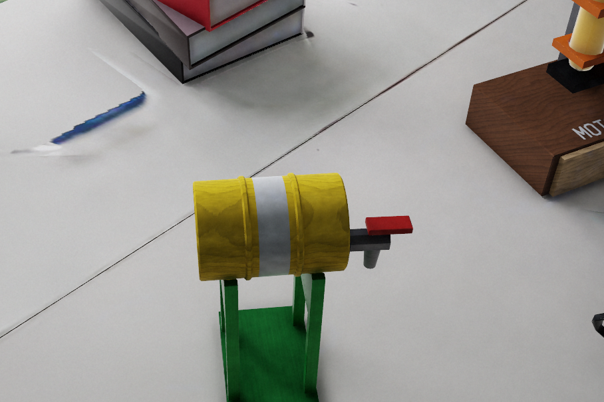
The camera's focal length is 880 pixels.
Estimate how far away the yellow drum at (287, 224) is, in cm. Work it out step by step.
Real span ≈ 8.8 cm
Opposite edges: (195, 231), (349, 220)
Apparent span = √((349 - 195)² + (231 - 220)²) = 154 px
Distance from the camera = focal length · real span / apparent span = 880 · 8.8 / 154 = 50.3 cm
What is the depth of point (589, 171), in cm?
77.2
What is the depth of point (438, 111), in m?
0.857
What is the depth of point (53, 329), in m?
0.650
